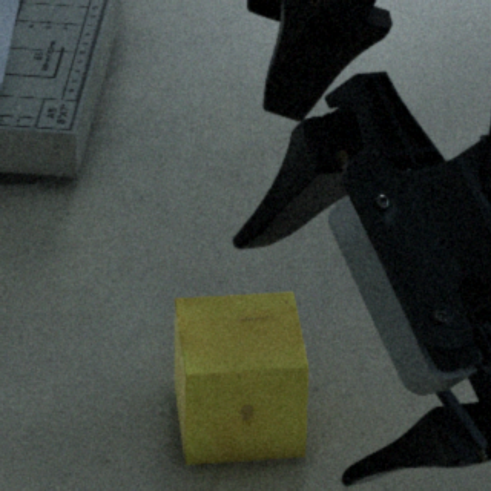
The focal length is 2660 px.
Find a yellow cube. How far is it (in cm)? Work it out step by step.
Position in the image: (246, 411)
Endpoints: (236, 294), (246, 460)
Size in the image = √((246 - 236)² + (460 - 294)²) = 166 px
Physical size ≈ 8.3 cm
Distance from the camera = focal length × physical size / size in the image = 2660 × 8.3 / 166 = 133.0 cm
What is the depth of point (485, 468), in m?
1.331
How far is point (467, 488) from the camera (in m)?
1.319
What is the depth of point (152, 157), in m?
1.531
